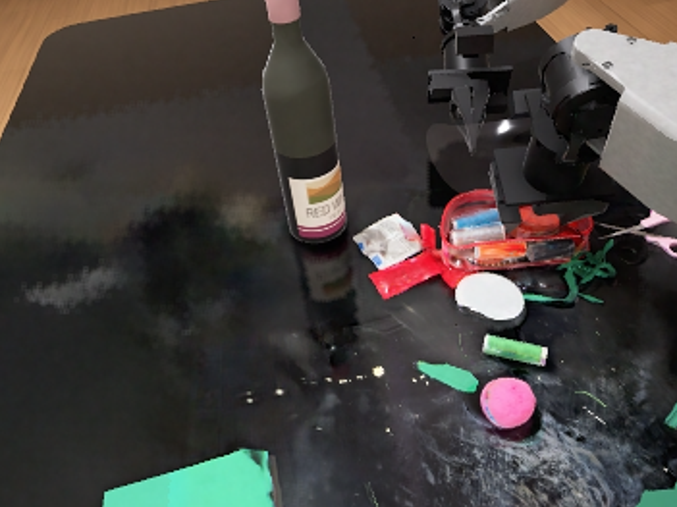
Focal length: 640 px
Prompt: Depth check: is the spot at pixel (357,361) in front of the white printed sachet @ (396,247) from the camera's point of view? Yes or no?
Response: yes

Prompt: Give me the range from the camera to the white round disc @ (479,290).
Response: 66.1 centimetres

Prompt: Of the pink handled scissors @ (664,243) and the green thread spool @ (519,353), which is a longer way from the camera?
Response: the pink handled scissors

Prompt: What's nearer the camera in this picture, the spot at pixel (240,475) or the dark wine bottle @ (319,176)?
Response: the spot at pixel (240,475)

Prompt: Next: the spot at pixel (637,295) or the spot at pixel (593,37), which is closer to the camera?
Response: the spot at pixel (593,37)

